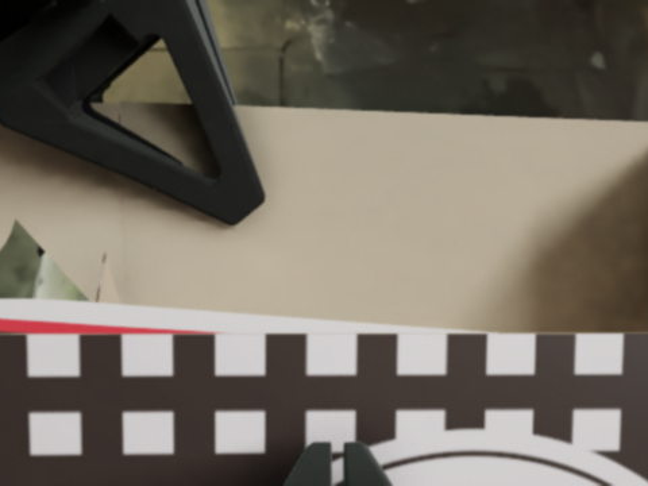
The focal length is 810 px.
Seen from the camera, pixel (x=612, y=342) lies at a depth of 121 mm.
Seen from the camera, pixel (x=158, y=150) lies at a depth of 256 mm.
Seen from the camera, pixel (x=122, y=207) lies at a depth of 261 mm.
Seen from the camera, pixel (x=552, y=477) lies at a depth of 122 mm.
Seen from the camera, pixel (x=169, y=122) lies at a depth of 255 mm.
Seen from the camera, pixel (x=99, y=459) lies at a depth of 119 mm.
